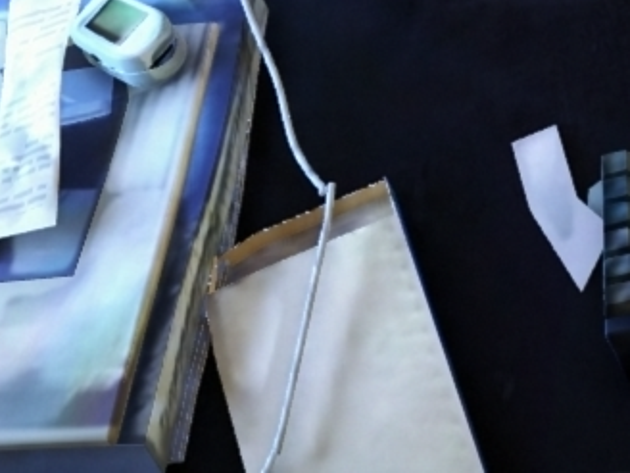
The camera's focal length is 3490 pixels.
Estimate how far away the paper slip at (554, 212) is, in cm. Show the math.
True size ≈ 2.4 cm
Edges: (537, 221), (580, 199)
Apparent size = √((580 - 537)² + (221 - 199)²) = 48 px
Depth = focal length × true size / apparent size = 3490 × 2.4 / 48 = 174.5 cm
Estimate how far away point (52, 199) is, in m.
1.82
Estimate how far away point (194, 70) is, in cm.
187.7
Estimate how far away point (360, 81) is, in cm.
188.8
